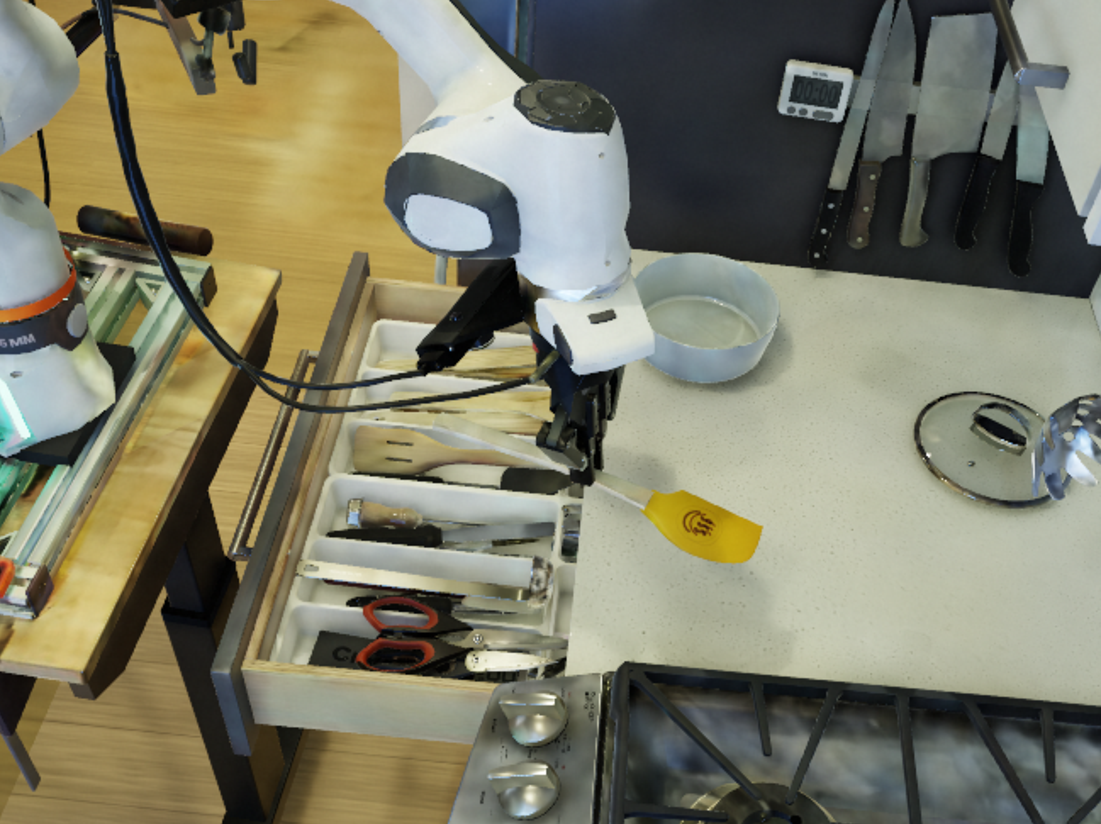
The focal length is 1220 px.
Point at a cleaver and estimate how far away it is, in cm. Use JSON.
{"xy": [957, 43], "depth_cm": 133.4}
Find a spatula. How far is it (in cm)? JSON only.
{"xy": [699, 540], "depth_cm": 105.7}
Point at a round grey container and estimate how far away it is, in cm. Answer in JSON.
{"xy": [693, 314], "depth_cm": 148.4}
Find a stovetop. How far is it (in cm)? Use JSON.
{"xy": [630, 670], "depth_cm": 108.7}
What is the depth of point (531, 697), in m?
1.050
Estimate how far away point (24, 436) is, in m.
1.214
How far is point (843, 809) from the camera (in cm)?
109.2
